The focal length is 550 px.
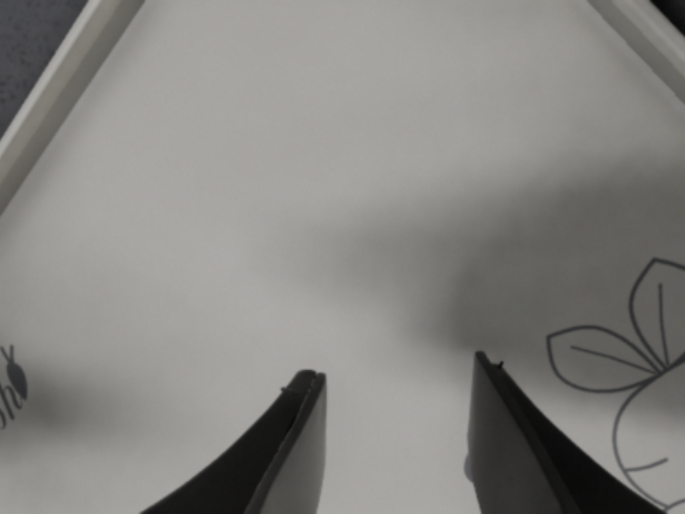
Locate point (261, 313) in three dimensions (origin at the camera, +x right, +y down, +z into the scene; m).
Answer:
(-0.026, 0.018, 0.181)

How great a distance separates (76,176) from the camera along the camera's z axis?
19.9 centimetres

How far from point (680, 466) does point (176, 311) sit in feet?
0.531

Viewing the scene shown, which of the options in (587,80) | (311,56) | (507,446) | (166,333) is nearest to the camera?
(507,446)

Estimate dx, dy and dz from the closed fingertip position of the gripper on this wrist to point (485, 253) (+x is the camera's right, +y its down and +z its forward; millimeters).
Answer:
(28, -32, 30)

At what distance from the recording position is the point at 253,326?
0.183m

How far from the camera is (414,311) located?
161 mm

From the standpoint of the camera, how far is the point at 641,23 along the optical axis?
0.117 meters

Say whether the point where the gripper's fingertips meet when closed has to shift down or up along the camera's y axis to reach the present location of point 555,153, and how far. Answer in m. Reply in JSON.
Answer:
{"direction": "up", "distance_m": 0.058}

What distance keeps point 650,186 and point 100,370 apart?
19.6 centimetres

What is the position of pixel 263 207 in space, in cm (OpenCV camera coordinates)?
(-2.5, -1.5, 17.3)

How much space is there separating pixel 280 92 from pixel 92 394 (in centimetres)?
13.8

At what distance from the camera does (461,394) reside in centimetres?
16.0

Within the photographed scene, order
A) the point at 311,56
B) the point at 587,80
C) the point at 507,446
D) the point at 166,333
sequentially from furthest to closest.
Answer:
the point at 166,333 > the point at 311,56 > the point at 587,80 > the point at 507,446

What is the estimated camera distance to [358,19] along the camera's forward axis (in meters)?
0.151

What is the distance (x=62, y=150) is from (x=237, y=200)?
0.071 meters

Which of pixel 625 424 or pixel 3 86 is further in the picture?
pixel 3 86

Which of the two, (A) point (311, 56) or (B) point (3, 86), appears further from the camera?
(B) point (3, 86)

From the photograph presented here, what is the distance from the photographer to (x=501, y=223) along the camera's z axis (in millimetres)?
147

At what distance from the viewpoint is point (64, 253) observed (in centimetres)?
20.8

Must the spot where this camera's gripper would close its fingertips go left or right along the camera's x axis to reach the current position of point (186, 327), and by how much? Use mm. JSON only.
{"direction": "left", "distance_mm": 66}

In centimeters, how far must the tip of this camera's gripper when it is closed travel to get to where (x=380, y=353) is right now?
4.8

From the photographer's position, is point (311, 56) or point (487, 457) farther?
point (311, 56)

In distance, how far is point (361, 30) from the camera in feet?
0.497

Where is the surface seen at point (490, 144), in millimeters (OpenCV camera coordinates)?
(40, -30, 144)

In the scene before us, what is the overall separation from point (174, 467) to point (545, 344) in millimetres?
143

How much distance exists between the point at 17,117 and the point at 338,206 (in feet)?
0.359
